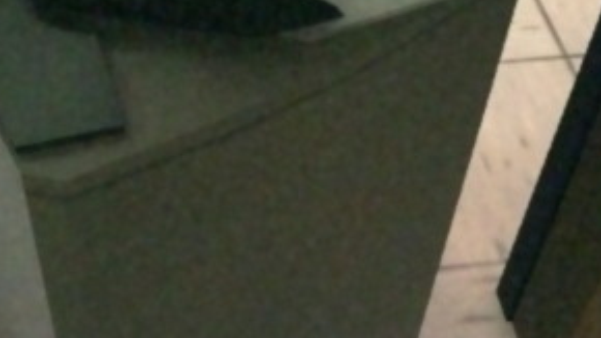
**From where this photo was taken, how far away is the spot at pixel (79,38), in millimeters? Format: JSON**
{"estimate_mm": 449}

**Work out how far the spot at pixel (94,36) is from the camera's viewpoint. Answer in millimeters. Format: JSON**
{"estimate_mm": 451}

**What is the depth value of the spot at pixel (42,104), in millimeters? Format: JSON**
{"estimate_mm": 421}

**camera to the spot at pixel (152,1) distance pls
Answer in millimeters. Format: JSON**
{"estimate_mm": 442}

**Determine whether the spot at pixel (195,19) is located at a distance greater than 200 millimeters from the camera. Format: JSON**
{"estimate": true}

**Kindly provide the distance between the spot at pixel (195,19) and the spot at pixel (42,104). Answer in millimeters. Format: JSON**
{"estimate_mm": 77}

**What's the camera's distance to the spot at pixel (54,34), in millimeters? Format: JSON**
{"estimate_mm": 450}

